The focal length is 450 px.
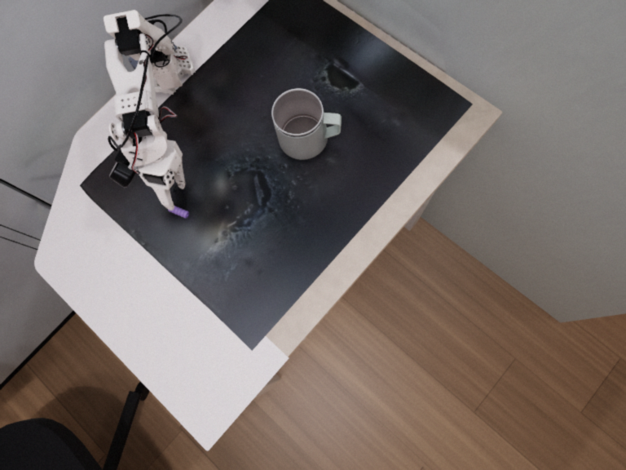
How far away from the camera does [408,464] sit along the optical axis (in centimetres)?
136.1

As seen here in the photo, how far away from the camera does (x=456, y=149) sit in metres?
0.820

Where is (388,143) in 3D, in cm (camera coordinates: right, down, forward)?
(13.9, -16.9, 83.0)

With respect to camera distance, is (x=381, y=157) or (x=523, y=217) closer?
(x=381, y=157)

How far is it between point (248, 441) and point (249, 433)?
0.077 feet

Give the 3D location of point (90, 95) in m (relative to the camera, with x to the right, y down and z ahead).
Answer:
(-0.474, -0.297, 0.957)

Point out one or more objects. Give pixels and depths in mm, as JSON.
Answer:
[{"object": "light grey cup", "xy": [296, 111], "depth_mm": 823}]

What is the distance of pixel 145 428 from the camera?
1.431 meters

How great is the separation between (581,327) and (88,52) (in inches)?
61.01

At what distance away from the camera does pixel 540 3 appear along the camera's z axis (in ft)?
2.012

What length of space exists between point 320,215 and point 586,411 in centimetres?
114.7

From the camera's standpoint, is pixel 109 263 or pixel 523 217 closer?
pixel 109 263

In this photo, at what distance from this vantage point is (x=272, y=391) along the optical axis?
1438 millimetres

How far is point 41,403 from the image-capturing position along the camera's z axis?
4.823 feet

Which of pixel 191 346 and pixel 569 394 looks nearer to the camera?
pixel 191 346

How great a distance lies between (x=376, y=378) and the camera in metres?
1.429

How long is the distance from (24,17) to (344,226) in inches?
25.13

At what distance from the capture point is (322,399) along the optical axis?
4.667 feet
